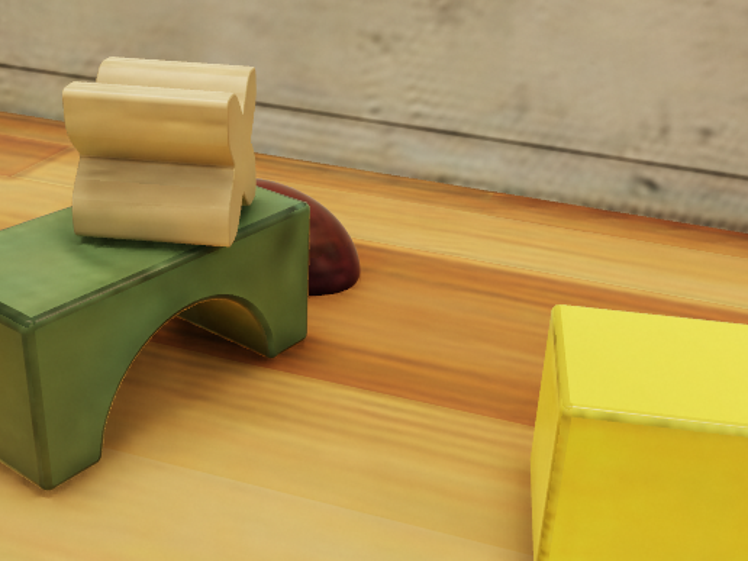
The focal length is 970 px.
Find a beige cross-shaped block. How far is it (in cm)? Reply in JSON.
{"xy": [167, 144], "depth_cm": 14.7}
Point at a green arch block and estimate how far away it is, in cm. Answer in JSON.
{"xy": [80, 316], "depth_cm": 13.7}
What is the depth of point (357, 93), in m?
0.267
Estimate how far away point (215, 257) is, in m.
0.157
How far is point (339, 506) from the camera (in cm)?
14.4
